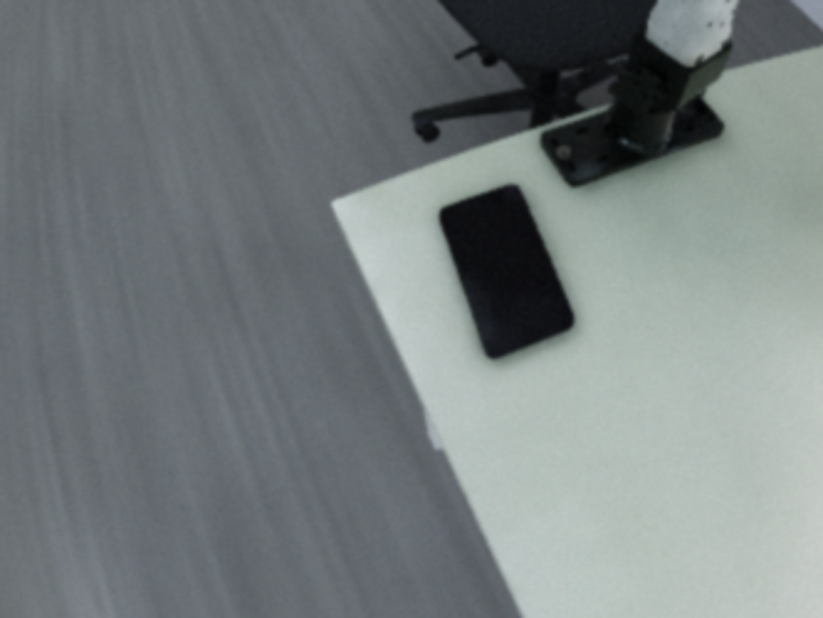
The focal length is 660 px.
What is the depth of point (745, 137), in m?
0.621
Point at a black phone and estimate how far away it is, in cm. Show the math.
Pixel: (512, 295)
Edge pixels: (462, 286), (548, 253)
Size in pixels = √((548 - 462)² + (286 - 253)²) = 92 px
Real size ≈ 8.3 cm
Distance from the camera = focal length × real size / size in pixels = 660 × 8.3 / 92 = 59.5 cm
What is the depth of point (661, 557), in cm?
46.6
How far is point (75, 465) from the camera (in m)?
1.286
